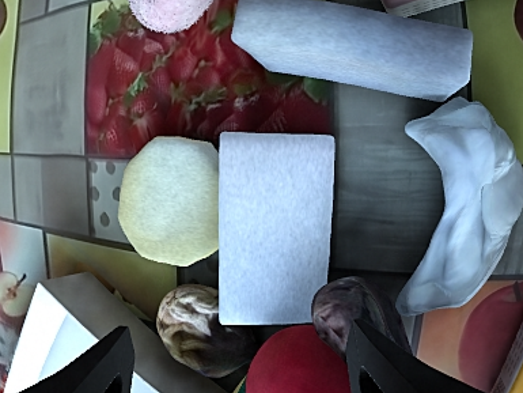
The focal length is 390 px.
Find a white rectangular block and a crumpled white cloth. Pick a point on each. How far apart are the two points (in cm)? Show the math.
White rectangular block: pixel (257, 241), depth ≈ 16.6 cm
Crumpled white cloth: pixel (488, 196), depth ≈ 12.9 cm
Offset across the image ≈ 9.2 cm
Depth offset = 16.6 − 12.9 = 3.7 cm
Total distance = √(offset across the image² + depth offset²) = √(9.2² + 3.7²) = 9.9 cm
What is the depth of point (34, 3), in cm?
25.5
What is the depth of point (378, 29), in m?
0.125
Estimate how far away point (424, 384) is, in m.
0.061
